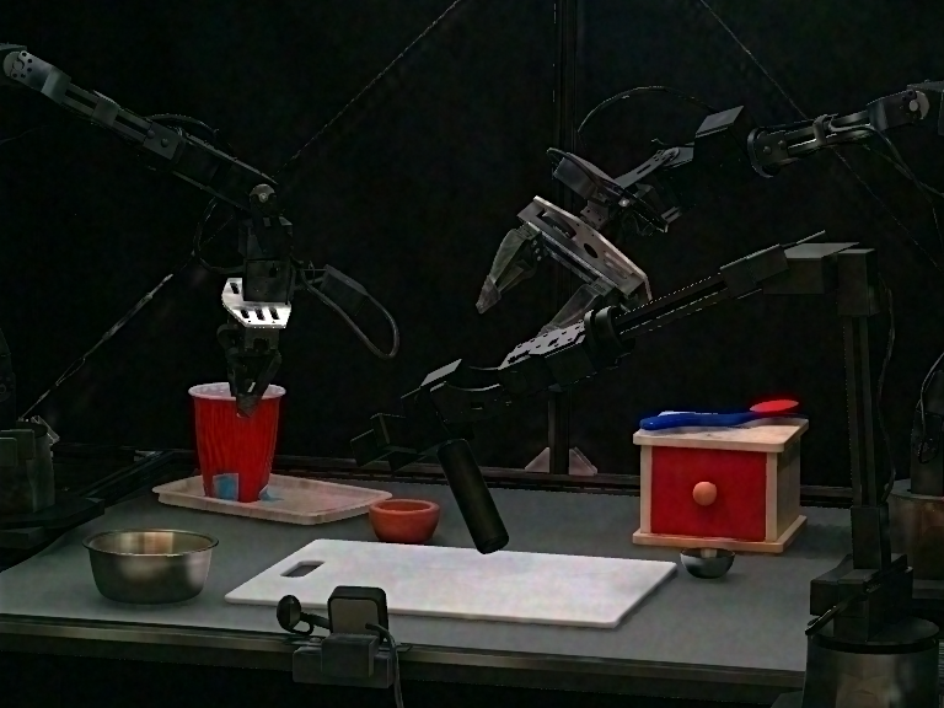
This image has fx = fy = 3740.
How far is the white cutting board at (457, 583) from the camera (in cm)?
353.6
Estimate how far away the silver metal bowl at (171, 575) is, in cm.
332.8
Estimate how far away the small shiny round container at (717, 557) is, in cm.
351.6
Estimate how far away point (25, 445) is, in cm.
301.2
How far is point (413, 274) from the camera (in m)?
3.947
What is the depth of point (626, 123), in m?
3.875
